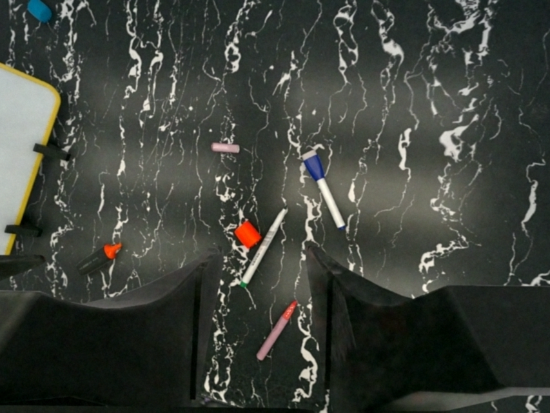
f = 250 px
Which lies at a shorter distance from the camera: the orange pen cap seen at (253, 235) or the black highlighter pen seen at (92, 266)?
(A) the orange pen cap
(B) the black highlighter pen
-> (A) the orange pen cap
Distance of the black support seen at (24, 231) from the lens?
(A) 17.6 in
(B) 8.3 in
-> (A) 17.6 in
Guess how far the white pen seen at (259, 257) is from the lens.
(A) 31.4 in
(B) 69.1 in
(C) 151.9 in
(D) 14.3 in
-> (D) 14.3 in
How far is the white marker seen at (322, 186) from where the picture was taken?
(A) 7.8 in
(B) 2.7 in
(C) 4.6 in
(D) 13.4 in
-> (D) 13.4 in
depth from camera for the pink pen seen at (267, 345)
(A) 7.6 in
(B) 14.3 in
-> (B) 14.3 in
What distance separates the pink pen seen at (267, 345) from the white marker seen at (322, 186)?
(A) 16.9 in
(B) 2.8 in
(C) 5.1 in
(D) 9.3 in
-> (D) 9.3 in
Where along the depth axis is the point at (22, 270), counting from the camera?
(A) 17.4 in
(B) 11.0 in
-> (B) 11.0 in
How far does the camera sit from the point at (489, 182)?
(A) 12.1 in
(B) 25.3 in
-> (A) 12.1 in
